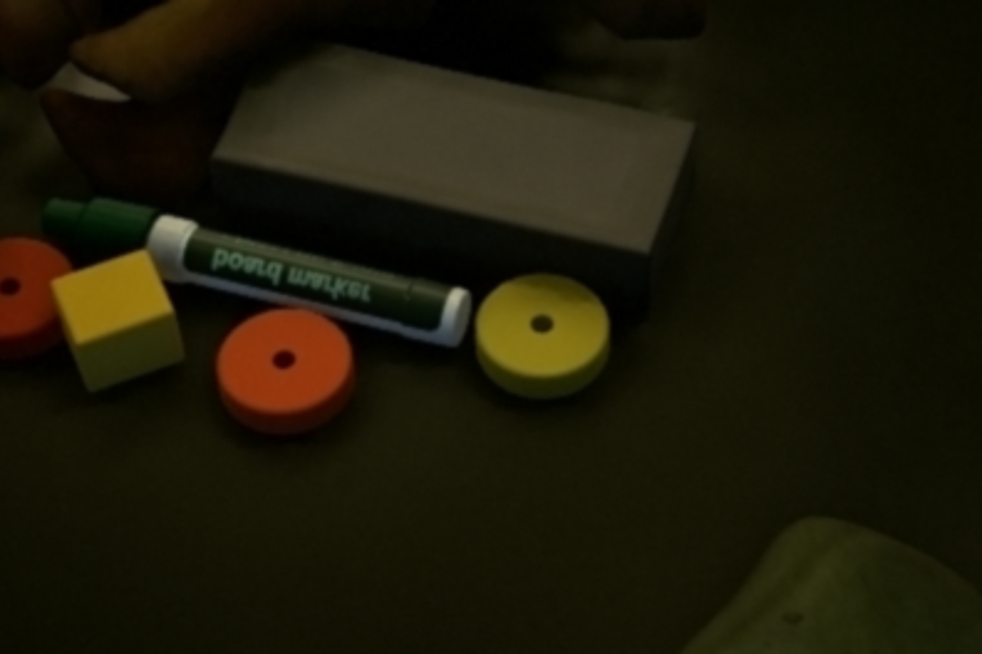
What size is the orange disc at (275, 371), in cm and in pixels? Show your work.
True span ≈ 3.7 cm
Edges: (215, 371), (353, 371)
Apparent span = 353 - 215 = 138 px
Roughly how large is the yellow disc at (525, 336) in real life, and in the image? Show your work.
True span ≈ 3.6 cm
Edges: (476, 336), (610, 336)
Apparent span = 610 - 476 = 134 px
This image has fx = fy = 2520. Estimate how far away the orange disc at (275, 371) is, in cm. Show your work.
Distance from the camera = focal length · true span / apparent span = 2520 · 3.7 / 138 = 67.6 cm
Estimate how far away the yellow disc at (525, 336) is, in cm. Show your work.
Distance from the camera = focal length · true span / apparent span = 2520 · 3.6 / 134 = 67.7 cm
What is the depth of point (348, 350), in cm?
67.8
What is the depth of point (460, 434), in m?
0.674
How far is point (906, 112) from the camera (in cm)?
73.5
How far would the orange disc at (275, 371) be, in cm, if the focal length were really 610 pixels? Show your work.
Distance from the camera = focal length · true span / apparent span = 610 · 3.7 / 138 = 16.4 cm
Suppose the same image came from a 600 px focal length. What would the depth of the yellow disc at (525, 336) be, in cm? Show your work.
Distance from the camera = focal length · true span / apparent span = 600 · 3.6 / 134 = 16.1 cm
